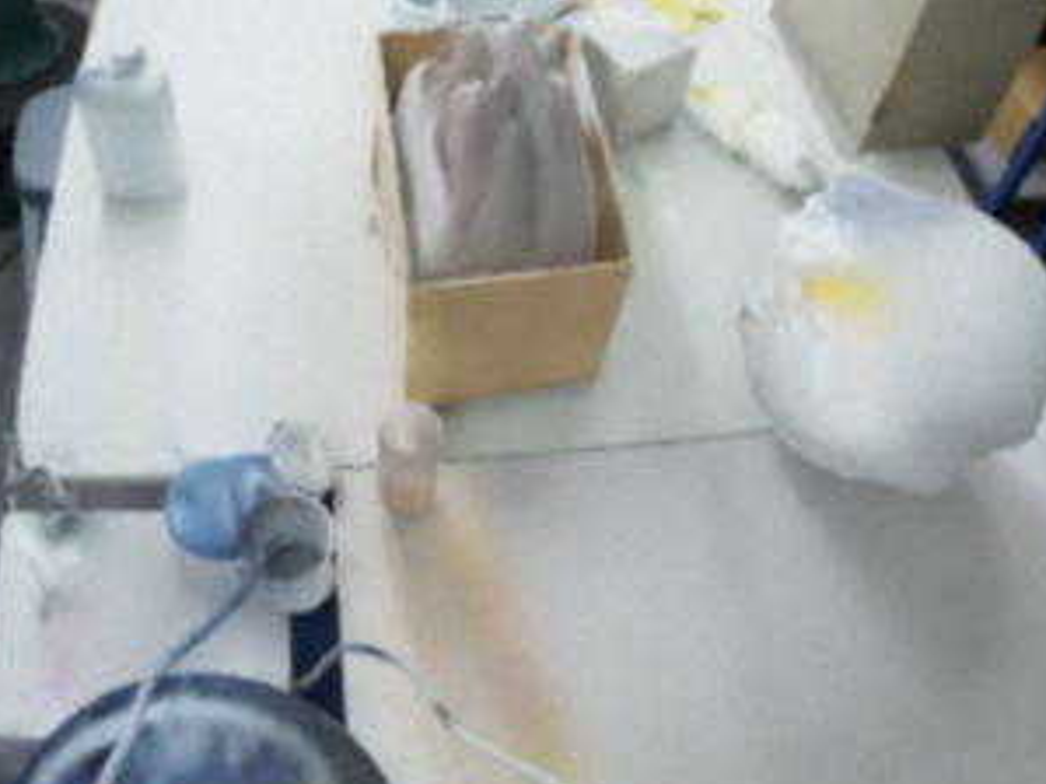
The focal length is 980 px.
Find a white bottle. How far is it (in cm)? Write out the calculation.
Pixel: (141, 120)
Edges: (87, 136), (178, 118)
Size in pixels = sqrt((178 - 87)**2 + (136 - 118)**2) = 93 px
Actual size ~ 10.7 cm
Distance = focal length * actual size / size in pixels = 980 * 10.7 / 93 = 112.8 cm
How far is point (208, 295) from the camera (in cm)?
106.1
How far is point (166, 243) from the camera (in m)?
1.105
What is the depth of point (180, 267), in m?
1.084
